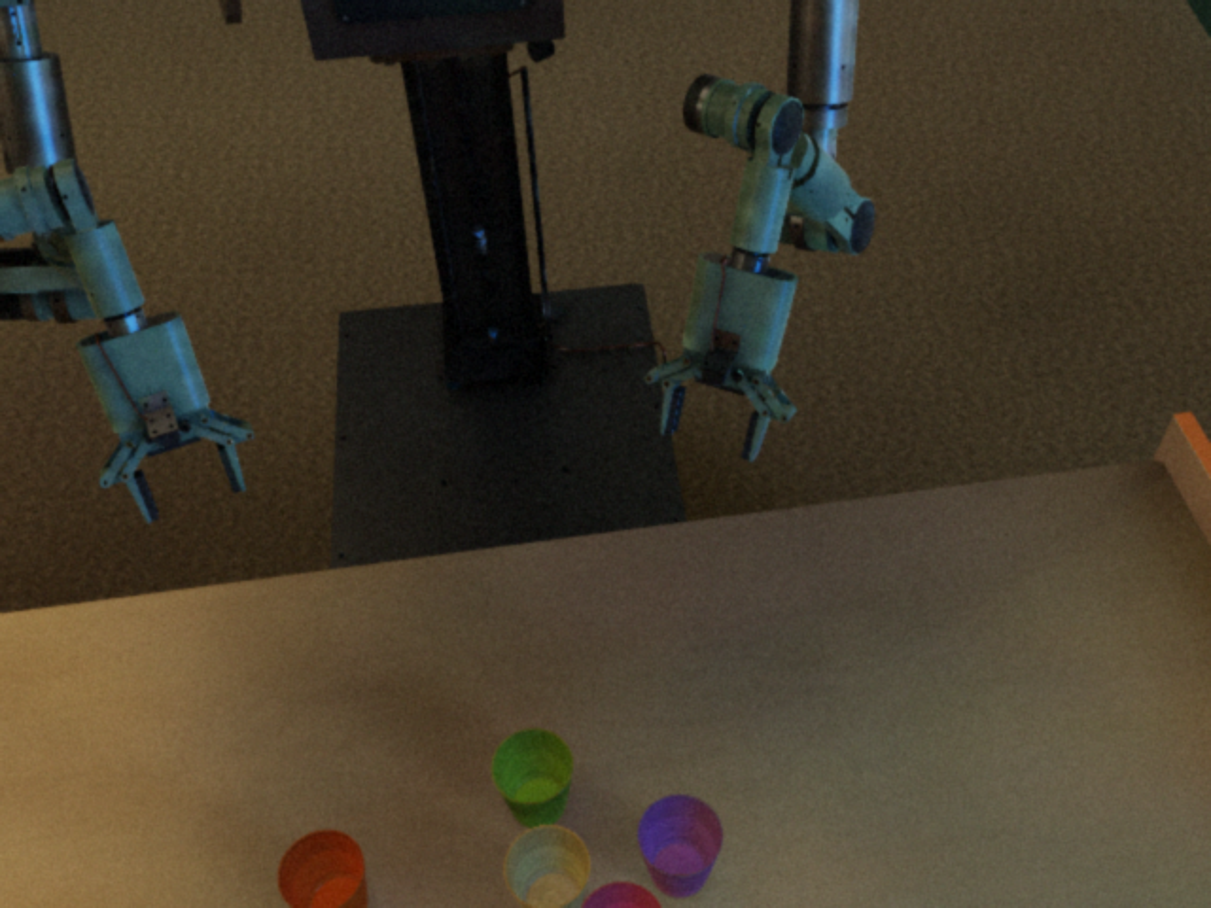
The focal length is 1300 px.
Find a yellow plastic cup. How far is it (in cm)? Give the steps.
Pixel: (544, 876)
Edge pixels: (503, 866), (589, 866)
Span in pixels = 589 − 503 = 86 px
Physical span ≈ 7.8 cm
Distance from the camera = focal length × physical span / span in pixels = 1300 × 7.8 / 86 = 117.9 cm
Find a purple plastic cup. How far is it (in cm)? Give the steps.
Pixel: (689, 850)
Edge pixels: (680, 794), (680, 898)
Span in pixels = 898 − 794 = 104 px
Physical span ≈ 9.7 cm
Distance from the camera = focal length × physical span / span in pixels = 1300 × 9.7 / 104 = 121.2 cm
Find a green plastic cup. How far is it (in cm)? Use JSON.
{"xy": [526, 770], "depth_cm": 128.2}
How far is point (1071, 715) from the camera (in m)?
1.32
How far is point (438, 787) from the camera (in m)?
1.29
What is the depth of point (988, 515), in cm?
148.2
